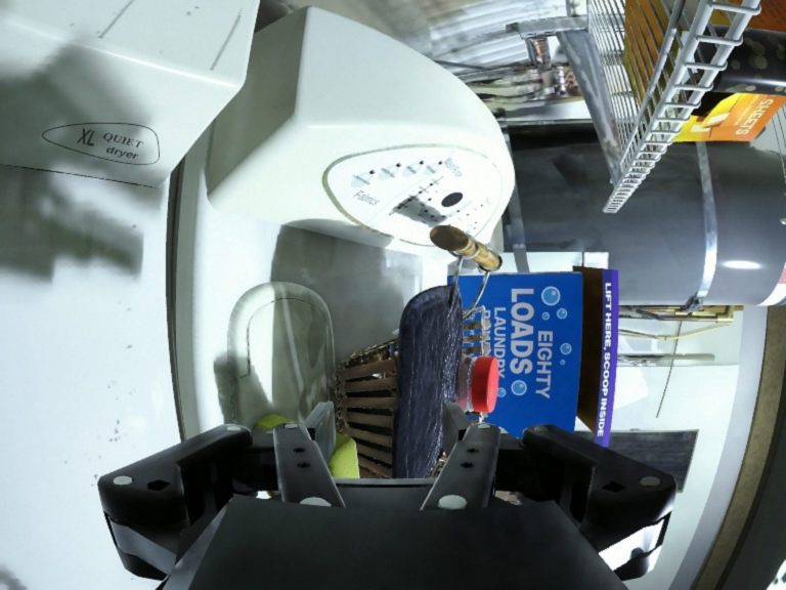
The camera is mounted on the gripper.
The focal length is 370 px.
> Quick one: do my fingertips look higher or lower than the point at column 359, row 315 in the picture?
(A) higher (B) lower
B
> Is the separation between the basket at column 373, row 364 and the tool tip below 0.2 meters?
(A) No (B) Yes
B
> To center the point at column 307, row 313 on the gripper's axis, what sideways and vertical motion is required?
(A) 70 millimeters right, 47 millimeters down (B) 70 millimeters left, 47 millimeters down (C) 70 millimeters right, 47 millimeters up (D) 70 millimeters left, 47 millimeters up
D
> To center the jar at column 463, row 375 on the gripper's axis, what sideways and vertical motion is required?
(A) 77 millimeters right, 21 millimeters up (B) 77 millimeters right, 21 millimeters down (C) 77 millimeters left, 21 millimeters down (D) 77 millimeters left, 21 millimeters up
B
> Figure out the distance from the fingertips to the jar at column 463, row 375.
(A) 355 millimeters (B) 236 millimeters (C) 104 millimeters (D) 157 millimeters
B
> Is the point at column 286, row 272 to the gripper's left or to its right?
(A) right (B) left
B
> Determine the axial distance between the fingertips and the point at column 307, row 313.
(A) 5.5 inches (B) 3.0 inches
A
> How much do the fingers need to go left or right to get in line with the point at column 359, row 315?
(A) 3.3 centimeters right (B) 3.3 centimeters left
B
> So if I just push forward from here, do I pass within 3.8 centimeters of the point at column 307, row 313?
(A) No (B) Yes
A
